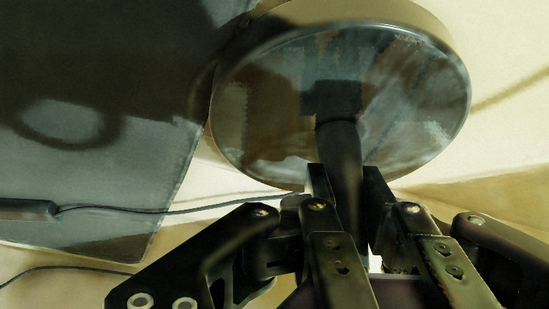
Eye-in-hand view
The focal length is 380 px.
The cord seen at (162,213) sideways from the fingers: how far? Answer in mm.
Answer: Left 107 mm
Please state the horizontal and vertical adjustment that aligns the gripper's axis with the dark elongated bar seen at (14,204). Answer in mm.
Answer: Left 211 mm, then down 55 mm
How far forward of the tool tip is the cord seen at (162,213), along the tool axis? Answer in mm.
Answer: 75 mm
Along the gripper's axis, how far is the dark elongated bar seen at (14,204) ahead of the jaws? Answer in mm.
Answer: 79 mm
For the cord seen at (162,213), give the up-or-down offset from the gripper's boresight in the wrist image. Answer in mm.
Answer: Down 59 mm
